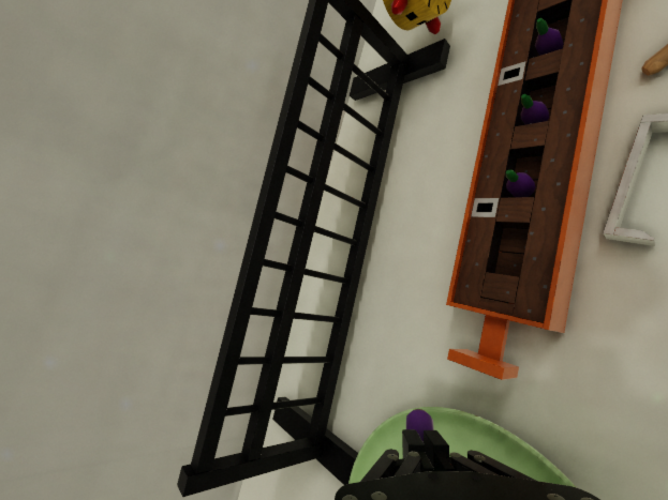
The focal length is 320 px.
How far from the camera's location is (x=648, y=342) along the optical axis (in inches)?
7.14

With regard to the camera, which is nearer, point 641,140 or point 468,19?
point 641,140

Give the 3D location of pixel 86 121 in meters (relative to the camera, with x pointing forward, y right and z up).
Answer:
(0.266, -0.205, 0.106)

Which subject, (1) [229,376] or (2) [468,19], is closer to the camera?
(1) [229,376]

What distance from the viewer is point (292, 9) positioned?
1.204ft

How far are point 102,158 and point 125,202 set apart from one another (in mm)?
40

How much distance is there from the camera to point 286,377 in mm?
400

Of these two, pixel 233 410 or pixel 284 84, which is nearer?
pixel 233 410

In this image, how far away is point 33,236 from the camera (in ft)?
0.841

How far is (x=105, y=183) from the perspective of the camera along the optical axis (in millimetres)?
281

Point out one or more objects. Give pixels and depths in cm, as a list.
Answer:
- railing (297, 427): 34.8 cm
- trough (498, 238): 22.8 cm
- bracket (620, 210): 19.2 cm

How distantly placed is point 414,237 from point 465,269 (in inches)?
3.42

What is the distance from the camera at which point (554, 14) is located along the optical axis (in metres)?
0.233

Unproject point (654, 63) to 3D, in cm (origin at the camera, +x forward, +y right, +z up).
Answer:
(19.9, 20.1, 11.7)

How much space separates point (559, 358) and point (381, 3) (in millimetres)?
469

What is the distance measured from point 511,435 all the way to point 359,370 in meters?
0.152

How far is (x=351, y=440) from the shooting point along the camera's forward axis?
0.311 metres

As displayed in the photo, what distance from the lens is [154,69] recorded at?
291mm
